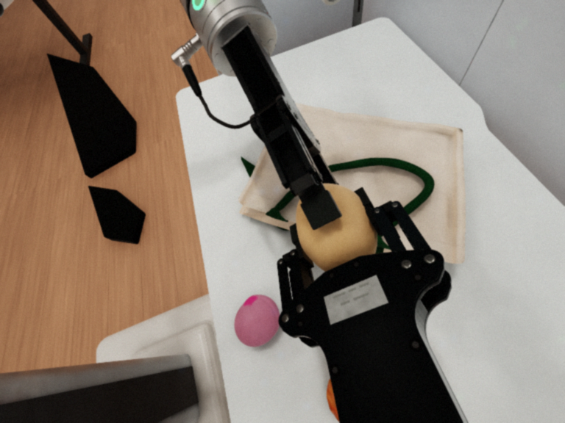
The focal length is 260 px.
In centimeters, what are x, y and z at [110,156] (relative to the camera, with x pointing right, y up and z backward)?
(-108.9, 35.2, -162.6)

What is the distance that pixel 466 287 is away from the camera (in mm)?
369

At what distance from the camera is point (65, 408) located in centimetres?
37.2

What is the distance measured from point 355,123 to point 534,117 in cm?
28.4

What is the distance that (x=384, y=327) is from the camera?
112 mm

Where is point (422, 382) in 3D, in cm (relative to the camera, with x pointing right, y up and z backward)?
(5.1, -6.3, -9.4)

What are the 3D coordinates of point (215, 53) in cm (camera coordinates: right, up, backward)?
(-5.0, 11.7, -19.1)

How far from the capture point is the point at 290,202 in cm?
41.5

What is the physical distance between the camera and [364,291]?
4.98 inches

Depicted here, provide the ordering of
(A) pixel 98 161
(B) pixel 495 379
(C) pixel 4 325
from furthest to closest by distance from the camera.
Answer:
(A) pixel 98 161
(C) pixel 4 325
(B) pixel 495 379

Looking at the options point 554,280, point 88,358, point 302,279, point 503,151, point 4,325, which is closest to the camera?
point 302,279

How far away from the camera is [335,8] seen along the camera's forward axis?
2.482 ft

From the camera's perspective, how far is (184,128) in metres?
0.61

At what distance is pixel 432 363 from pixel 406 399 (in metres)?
0.02

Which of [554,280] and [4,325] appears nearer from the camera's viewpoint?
[554,280]

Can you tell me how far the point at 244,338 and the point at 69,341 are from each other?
4.365ft

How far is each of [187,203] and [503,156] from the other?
4.391 feet

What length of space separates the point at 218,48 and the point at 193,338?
802mm

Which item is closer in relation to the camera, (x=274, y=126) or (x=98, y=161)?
(x=274, y=126)

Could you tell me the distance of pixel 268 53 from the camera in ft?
0.69

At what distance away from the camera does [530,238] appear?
1.261 ft

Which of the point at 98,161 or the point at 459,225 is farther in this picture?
the point at 98,161
